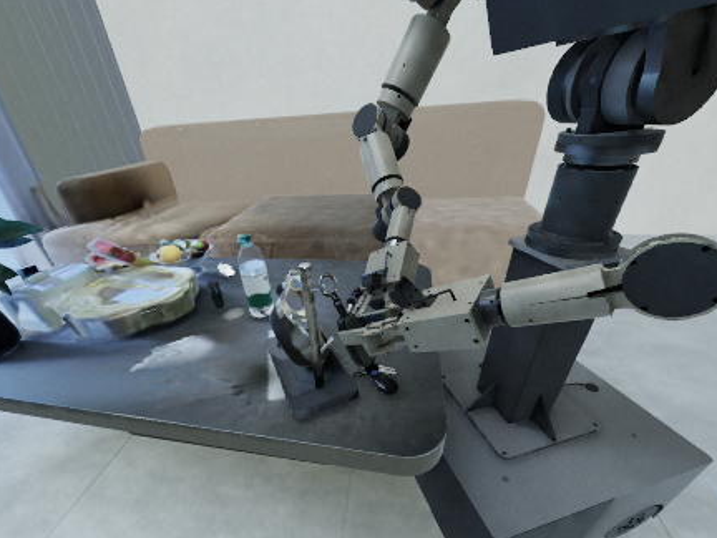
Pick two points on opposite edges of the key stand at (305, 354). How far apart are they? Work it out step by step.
True span: about 26.2 cm
Edges: (279, 284), (327, 410)
Apparent span = sqrt((327 - 279)^2 + (410 - 284)^2) = 135 px
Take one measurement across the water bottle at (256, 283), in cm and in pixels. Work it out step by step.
True span: about 19.5 cm
Edges: (247, 246), (265, 316)
Apparent span = sqrt((265 - 247)^2 + (316 - 246)^2) = 72 px
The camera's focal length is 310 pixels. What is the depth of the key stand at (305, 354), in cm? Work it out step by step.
Depth = focal length * true span / apparent span = 310 * 26.2 / 135 = 60.2 cm
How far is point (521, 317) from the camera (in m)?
0.278
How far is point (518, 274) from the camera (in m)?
0.594
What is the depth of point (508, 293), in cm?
28.3
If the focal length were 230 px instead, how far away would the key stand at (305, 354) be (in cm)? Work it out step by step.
Depth = focal length * true span / apparent span = 230 * 26.2 / 135 = 44.6 cm
